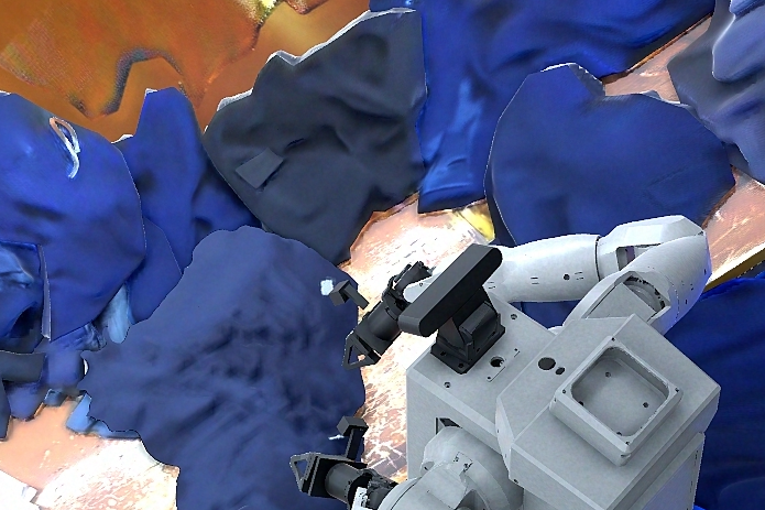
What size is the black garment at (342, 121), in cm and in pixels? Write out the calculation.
True size ≈ 38.2 cm
Edges: (277, 51), (411, 195)
Size in pixels = √((411 − 277)² + (195 − 51)²) = 197 px
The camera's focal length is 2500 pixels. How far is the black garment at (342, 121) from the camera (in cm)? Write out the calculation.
Distance from the camera = focal length × true size ÷ size in pixels = 2500 × 38.2 ÷ 197 = 484.8 cm
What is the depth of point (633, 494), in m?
3.301
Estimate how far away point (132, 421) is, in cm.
438.8
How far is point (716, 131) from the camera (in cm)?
472.0
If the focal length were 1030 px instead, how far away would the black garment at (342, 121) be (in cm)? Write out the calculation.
Distance from the camera = focal length × true size ÷ size in pixels = 1030 × 38.2 ÷ 197 = 199.7 cm
